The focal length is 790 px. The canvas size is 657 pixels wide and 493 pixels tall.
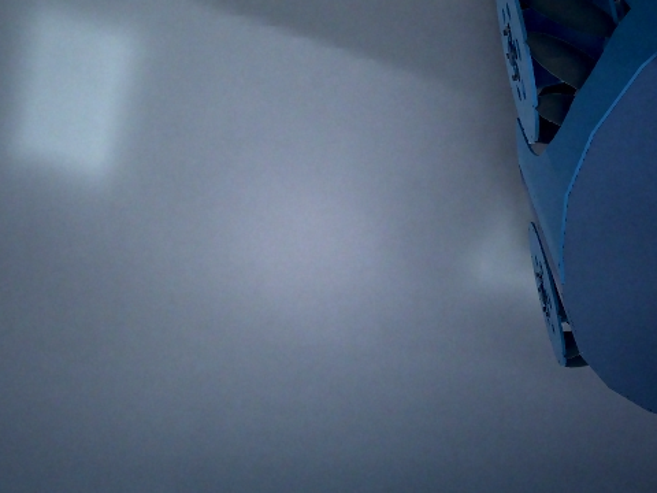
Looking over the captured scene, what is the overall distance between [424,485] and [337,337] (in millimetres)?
413

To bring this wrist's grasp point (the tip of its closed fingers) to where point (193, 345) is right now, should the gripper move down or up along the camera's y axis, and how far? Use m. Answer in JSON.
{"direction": "down", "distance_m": 0.148}

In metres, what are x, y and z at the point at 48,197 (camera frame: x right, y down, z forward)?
(-0.373, -0.065, 1.042)

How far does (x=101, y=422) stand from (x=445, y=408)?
57.9 centimetres

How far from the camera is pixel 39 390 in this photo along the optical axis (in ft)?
4.210

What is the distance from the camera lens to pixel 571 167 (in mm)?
696

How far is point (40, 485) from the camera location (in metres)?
1.447

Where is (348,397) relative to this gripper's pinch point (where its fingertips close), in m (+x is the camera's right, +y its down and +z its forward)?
(0.032, 0.241, 1.223)

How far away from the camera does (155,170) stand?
1.016 meters

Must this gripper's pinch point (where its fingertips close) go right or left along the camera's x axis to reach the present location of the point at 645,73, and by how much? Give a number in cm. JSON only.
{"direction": "right", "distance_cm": 25.0}

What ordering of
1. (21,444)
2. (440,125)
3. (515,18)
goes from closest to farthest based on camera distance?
(515,18) → (440,125) → (21,444)

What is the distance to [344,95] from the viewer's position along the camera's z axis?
37.44 inches

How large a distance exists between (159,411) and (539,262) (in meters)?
0.688

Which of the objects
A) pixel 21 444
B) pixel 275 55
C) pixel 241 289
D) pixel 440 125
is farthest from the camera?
pixel 21 444

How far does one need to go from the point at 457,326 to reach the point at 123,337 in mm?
509

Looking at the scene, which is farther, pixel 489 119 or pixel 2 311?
pixel 2 311

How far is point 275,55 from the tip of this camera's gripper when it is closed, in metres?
0.879

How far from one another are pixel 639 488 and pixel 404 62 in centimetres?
96.4

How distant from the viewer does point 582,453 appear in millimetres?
1387

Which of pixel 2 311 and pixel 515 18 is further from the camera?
pixel 2 311

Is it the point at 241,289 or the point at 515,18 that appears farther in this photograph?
the point at 241,289

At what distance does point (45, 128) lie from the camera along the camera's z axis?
3.203 feet

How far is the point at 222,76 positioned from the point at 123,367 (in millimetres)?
543

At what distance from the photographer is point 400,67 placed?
0.929m

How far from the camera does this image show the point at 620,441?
4.481 ft

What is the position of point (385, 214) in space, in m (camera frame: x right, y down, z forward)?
(0.076, -0.043, 1.062)

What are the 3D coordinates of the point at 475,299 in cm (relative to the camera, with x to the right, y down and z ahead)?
(21.4, 7.7, 115.9)
